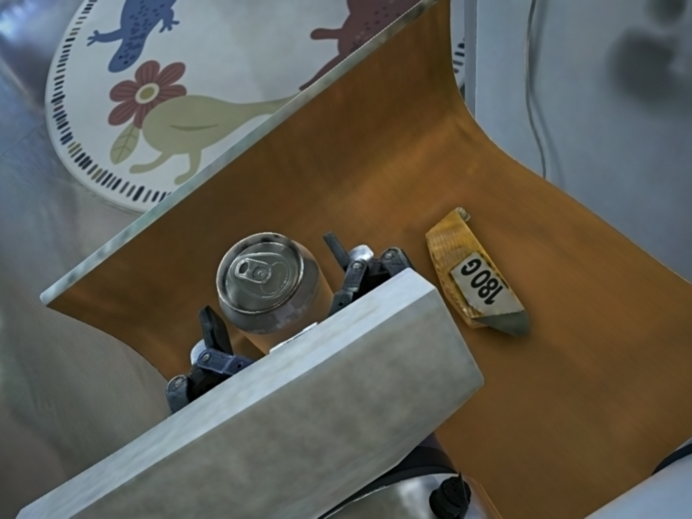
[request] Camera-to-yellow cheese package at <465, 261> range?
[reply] 36.2 cm
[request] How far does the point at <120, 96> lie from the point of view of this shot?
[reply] 151.5 cm
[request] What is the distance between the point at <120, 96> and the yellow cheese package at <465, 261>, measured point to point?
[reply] 148.5 cm
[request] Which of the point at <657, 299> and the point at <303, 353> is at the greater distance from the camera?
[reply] the point at <657, 299>
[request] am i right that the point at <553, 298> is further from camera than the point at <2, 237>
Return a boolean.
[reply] false
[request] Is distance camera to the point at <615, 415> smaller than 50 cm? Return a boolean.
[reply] true
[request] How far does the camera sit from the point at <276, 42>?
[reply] 145.9 cm
